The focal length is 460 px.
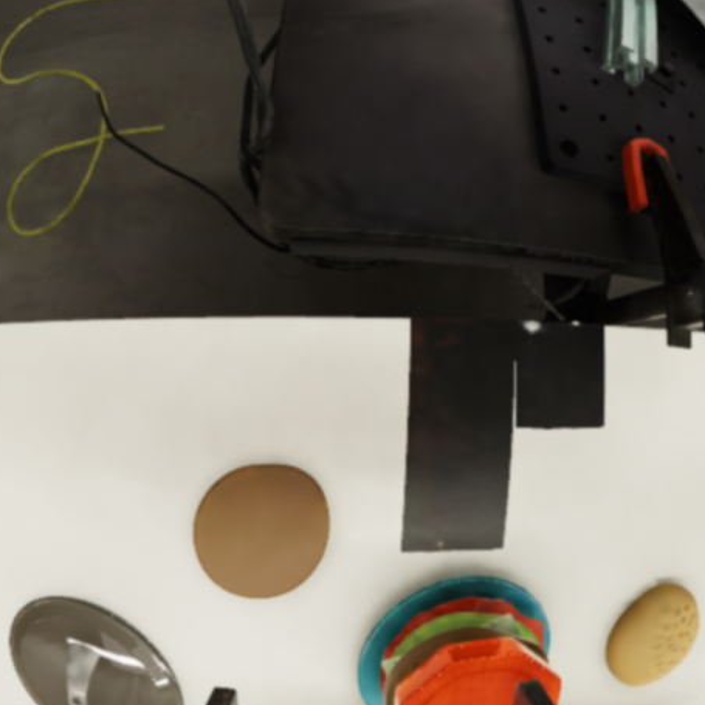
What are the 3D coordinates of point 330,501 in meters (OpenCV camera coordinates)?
(-0.010, 0.065, 0.196)

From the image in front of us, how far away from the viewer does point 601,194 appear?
0.702 feet

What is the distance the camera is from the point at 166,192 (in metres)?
0.970

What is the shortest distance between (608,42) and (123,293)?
100.4 cm

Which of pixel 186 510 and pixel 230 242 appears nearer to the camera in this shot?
pixel 186 510

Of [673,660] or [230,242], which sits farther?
[230,242]

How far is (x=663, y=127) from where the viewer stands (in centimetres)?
20.8

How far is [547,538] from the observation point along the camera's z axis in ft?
0.656

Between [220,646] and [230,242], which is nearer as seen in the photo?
[220,646]

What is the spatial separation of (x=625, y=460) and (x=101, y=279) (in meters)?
1.058

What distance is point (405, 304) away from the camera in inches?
38.58

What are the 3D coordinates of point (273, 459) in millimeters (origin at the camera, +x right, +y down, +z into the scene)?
(-34, 47, 196)

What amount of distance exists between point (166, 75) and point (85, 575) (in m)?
1.208

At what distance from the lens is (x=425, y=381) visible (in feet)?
0.661

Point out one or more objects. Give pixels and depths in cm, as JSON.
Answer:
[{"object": "burger tomato", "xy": [478, 605], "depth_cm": 17.6}, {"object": "brown disc", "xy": [253, 510], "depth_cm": 19.0}, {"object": "round lid", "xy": [93, 670], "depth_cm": 17.3}, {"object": "toy burger bun", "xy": [656, 629], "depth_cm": 18.0}]

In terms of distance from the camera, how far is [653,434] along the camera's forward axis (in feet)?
0.676

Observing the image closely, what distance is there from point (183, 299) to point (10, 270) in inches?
20.04

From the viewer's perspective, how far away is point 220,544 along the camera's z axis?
0.188m
